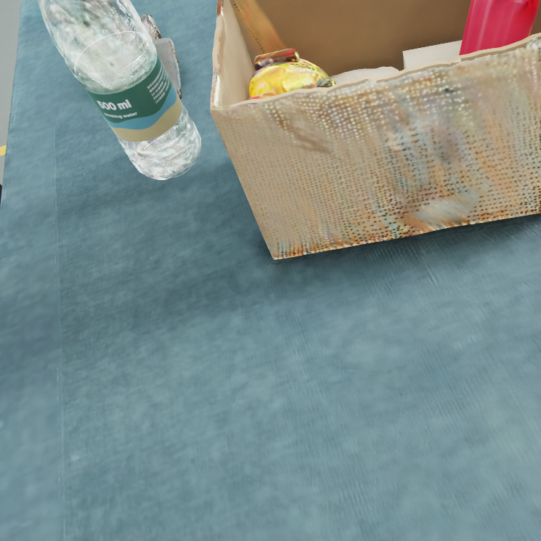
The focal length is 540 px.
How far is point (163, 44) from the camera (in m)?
0.569
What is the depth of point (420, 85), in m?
0.298
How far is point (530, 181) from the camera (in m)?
0.371
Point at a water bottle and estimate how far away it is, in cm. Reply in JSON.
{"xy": [157, 152], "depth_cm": 46.2}
